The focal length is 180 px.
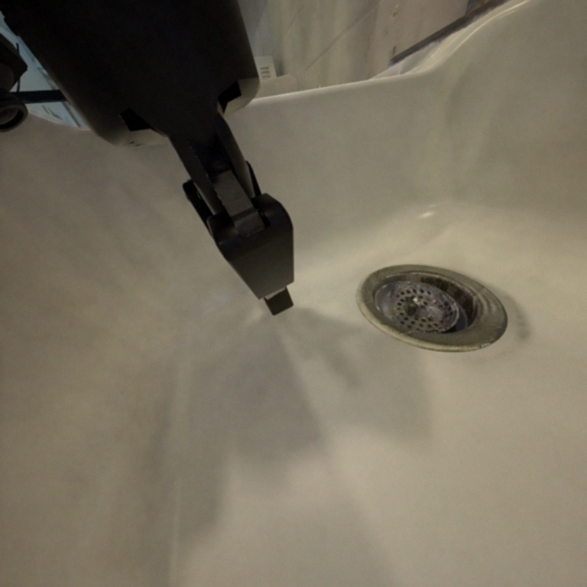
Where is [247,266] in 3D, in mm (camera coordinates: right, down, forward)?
(-18, -11, 69)

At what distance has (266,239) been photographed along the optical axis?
0.202ft

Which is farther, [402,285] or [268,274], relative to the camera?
[402,285]

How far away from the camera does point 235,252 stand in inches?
2.35

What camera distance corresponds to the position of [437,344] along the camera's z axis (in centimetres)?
13.3

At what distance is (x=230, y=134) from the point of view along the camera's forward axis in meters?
0.064

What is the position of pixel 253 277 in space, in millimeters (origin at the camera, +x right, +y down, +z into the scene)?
(-18, -7, 80)

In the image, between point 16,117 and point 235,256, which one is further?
point 16,117

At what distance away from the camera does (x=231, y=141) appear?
6.4cm

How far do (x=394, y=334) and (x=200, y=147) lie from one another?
16.6 cm

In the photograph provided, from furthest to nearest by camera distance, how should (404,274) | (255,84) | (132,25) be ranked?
(404,274) → (255,84) → (132,25)

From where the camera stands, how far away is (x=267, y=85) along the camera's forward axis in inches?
22.51

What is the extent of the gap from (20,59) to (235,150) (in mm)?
126

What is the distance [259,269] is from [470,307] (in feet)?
0.656

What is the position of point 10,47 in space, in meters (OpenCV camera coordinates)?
(-0.130, -0.113, 0.081)

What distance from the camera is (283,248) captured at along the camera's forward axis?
7.1 centimetres

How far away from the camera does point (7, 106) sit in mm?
77

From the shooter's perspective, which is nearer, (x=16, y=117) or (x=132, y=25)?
(x=132, y=25)

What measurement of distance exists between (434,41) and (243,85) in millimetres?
359

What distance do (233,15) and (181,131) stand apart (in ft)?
0.132

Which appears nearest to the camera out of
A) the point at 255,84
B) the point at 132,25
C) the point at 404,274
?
the point at 132,25

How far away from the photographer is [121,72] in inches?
1.95

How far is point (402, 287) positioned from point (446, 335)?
0.261 feet
